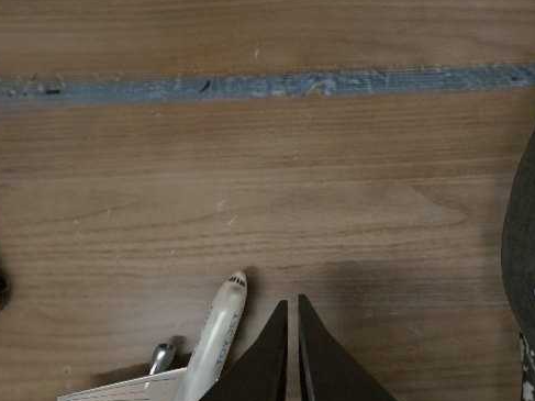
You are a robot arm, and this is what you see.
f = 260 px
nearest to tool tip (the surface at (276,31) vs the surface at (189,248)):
surface at (189,248)
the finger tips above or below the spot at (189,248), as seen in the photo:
below
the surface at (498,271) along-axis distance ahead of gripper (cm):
4
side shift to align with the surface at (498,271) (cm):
right: 13
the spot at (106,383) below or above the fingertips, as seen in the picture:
below
